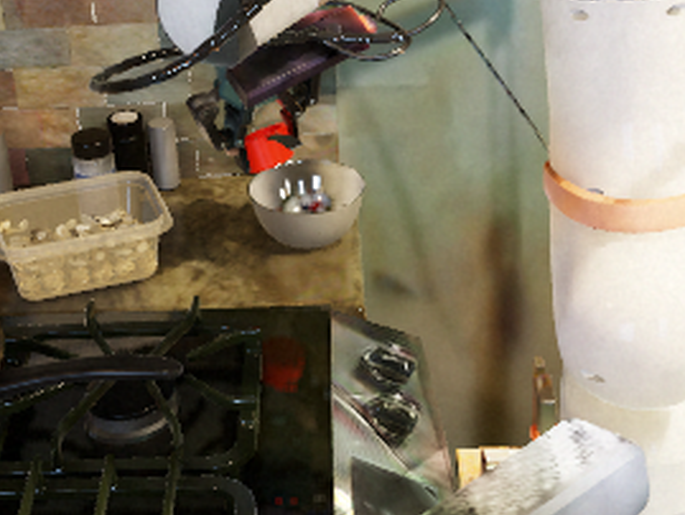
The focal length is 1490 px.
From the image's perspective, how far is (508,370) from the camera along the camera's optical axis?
74.04 inches

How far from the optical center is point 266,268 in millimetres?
1537

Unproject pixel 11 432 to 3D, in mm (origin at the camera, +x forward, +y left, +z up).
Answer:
(1303, 291, -153)

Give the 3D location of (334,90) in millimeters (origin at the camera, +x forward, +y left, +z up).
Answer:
(1672, 9, 187)

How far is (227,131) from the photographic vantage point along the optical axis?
1.443 metres

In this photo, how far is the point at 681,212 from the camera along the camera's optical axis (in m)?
0.867

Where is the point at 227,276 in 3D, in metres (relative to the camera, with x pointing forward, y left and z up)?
(1.526, 0.118, -0.019)

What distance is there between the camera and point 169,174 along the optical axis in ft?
5.521

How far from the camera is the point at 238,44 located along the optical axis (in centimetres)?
117.8

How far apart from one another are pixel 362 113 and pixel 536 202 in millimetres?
235

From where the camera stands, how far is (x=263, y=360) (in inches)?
54.66

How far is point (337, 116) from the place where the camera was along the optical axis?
1.698 m

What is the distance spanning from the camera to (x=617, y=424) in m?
0.995
